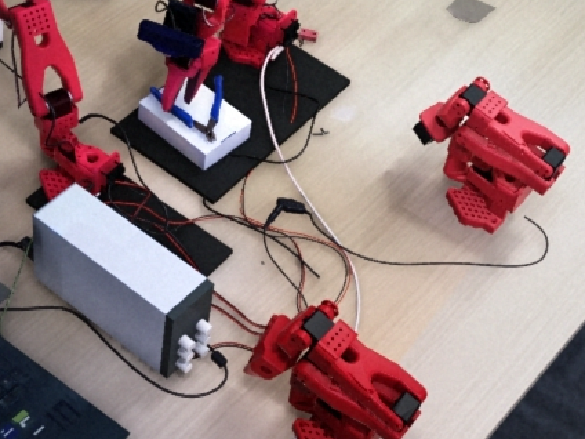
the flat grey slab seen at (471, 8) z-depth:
7ft
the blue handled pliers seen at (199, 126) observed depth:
6ft
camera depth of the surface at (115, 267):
5ft
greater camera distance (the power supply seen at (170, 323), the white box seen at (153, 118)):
The white box
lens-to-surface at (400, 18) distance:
7ft
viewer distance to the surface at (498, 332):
5ft
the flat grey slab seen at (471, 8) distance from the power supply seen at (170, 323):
3ft
